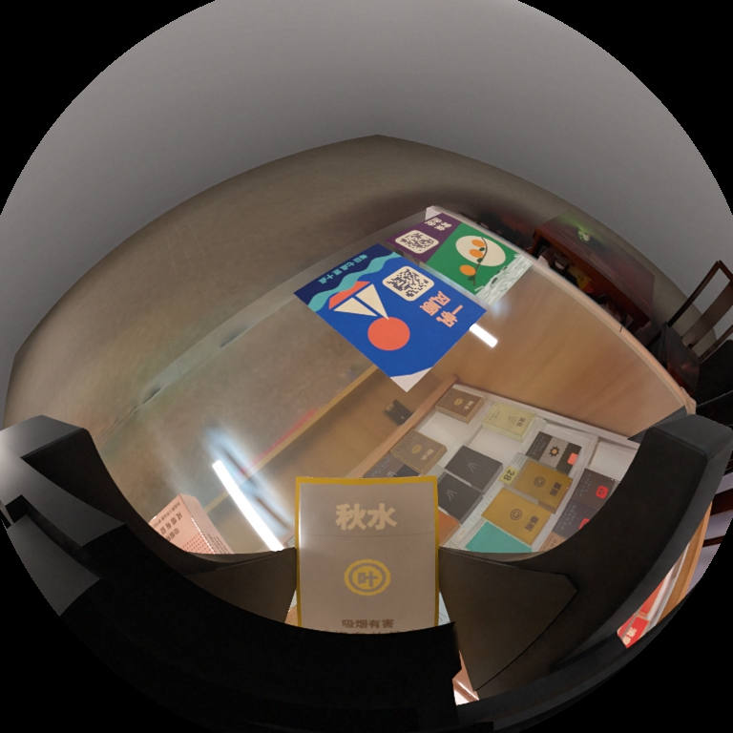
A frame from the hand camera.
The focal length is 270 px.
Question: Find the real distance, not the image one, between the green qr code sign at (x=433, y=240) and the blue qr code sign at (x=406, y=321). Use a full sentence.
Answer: In the real scene, the green qr code sign at (x=433, y=240) and the blue qr code sign at (x=406, y=321) are separated by 13.7 cm, point to point.

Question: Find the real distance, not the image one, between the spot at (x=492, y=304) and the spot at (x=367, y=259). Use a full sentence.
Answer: In the real scene, the spot at (x=492, y=304) and the spot at (x=367, y=259) are separated by 13.7 cm, point to point.

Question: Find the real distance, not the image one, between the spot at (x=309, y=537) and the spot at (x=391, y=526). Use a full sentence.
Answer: In the real scene, the spot at (x=309, y=537) and the spot at (x=391, y=526) are separated by 3.6 cm, point to point.

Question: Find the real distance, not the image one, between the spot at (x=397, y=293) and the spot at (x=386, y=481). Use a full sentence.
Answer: In the real scene, the spot at (x=397, y=293) and the spot at (x=386, y=481) are separated by 17.9 cm, point to point.

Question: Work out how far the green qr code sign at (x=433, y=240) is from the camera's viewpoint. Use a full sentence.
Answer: The green qr code sign at (x=433, y=240) is at a depth of 29.5 cm.

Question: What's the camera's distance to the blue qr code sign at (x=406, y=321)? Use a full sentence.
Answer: The camera sees the blue qr code sign at (x=406, y=321) at a depth of 22.9 cm.

